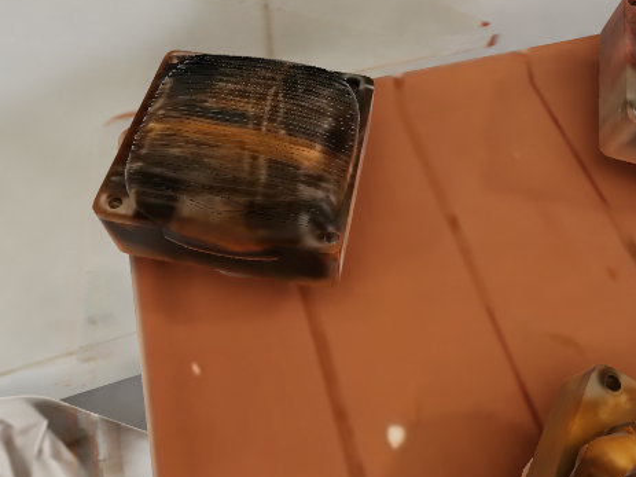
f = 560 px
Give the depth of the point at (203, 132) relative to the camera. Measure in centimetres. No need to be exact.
The camera is 18 cm from the point at (203, 132).
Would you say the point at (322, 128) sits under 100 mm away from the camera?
No
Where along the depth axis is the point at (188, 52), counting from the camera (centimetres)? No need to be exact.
Depth: 21 cm.
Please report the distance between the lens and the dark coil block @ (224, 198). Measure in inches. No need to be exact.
7 in from the camera.
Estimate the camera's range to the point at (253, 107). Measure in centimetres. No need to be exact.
The point at (253, 107) sits about 18 cm away.
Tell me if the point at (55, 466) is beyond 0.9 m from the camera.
No
